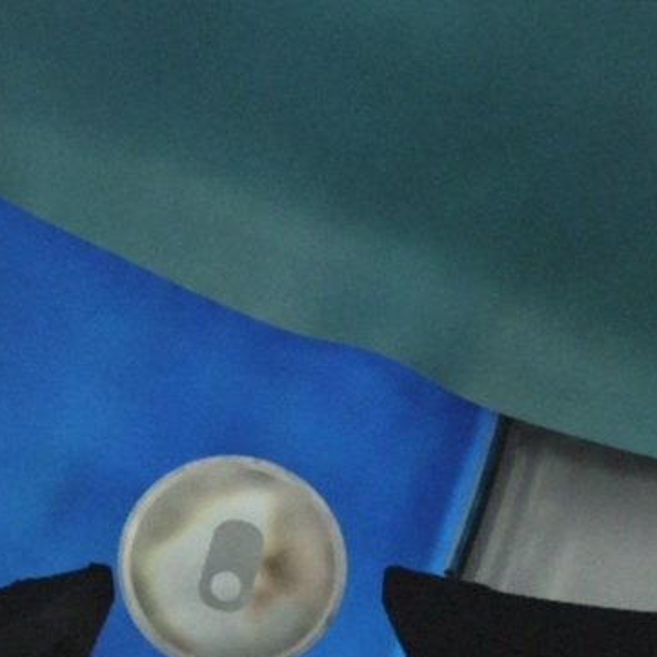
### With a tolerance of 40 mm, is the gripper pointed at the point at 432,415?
No.

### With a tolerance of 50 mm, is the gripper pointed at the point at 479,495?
No.

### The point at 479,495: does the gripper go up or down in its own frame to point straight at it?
Down.

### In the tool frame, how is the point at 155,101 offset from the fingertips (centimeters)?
Left 4.1 cm, then up 14.6 cm, then forward 11.0 cm.

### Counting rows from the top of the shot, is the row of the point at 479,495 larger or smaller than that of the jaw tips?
Smaller.

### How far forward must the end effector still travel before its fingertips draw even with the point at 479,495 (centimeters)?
Approximately 8.1 cm.

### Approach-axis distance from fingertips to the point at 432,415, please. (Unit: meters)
Approximately 0.109 m.

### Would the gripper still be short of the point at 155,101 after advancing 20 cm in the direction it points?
No.

